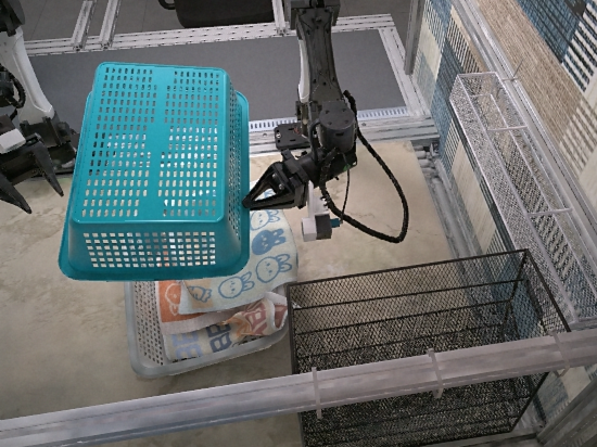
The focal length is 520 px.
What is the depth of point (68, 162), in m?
1.24
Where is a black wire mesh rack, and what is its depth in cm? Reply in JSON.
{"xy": [430, 352], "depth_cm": 56.3}
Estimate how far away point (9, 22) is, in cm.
102.3
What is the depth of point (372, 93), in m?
1.46
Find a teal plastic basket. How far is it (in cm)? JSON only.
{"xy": [157, 138], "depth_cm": 75.0}
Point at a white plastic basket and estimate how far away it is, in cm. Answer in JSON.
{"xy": [148, 365], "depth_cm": 86.8}
